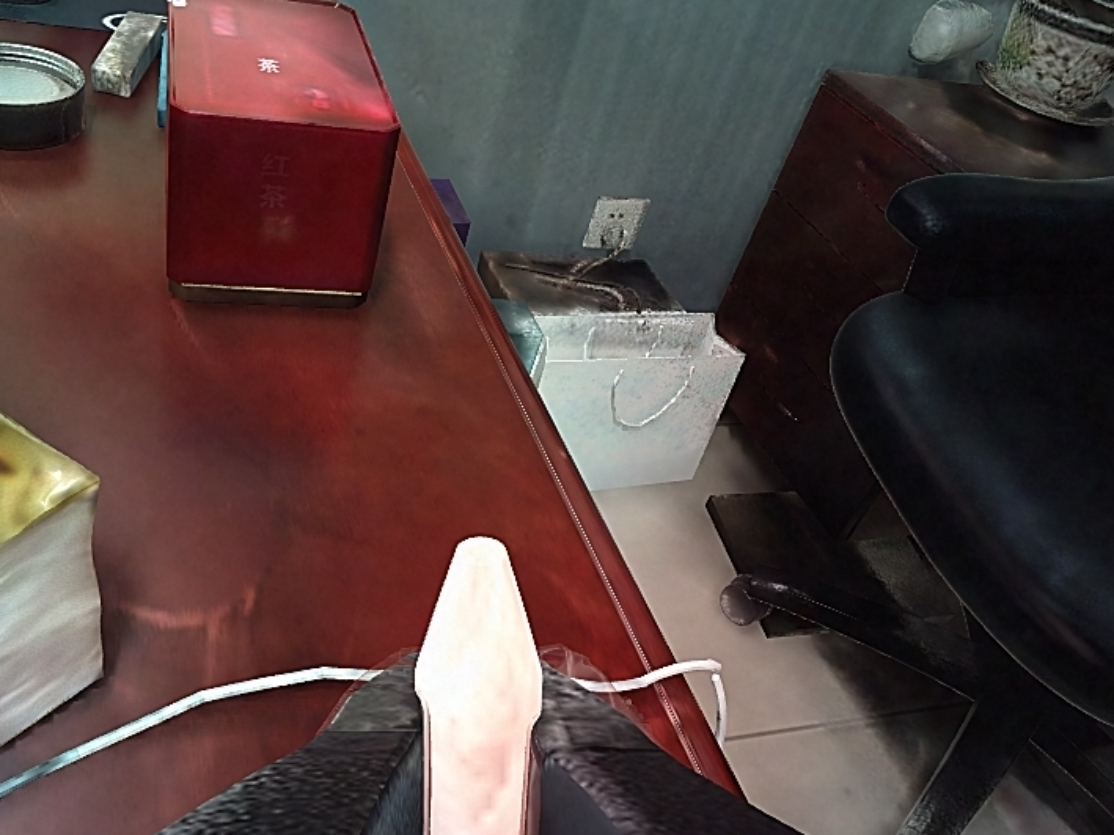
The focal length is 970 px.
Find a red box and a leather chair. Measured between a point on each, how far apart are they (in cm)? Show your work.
Red box: pixel (283, 208), depth ~ 42.5 cm
Leather chair: pixel (1084, 576), depth ~ 83.4 cm
Difference in the image plane ~ 66.3 cm
Depth difference = 83.4 - 42.5 = 40.9 cm
Total distance = sqrt(difference in the image plane**2 + depth difference**2) = sqrt(66.3**2 + 40.9**2) = 77.9 cm
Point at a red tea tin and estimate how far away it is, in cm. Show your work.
Position in the image: (223, 293)
Edge pixels: (168, 289), (364, 301)
Apparent size = sqrt((364 - 168)**2 + (301 - 289)**2) = 196 px
True size ~ 9.2 cm
Depth = focal length * true size / apparent size = 970 * 9.2 / 196 = 45.5 cm
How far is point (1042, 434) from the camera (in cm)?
92.7
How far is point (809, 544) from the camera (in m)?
1.44
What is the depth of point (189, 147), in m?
0.40
